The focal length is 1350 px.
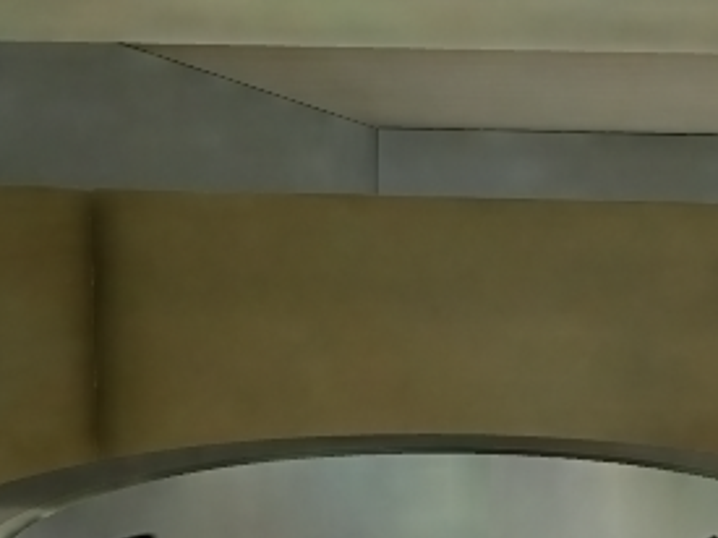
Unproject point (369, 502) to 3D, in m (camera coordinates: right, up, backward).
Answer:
(0.001, -0.028, -0.161)

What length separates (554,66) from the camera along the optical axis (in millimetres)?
383

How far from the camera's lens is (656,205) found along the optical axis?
0.853ft

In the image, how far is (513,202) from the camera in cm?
26.6

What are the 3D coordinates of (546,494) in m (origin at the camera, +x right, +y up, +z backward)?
(0.022, -0.027, -0.159)

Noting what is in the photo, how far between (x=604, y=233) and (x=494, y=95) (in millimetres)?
226

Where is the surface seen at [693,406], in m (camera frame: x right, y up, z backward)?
(0.065, -0.027, -0.260)

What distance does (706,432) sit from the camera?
25.9 cm

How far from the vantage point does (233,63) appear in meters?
0.412

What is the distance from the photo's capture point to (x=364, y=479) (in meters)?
0.161

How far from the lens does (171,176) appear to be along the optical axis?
403 mm

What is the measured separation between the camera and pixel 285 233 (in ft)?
0.905

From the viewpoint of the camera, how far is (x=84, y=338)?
0.282 metres
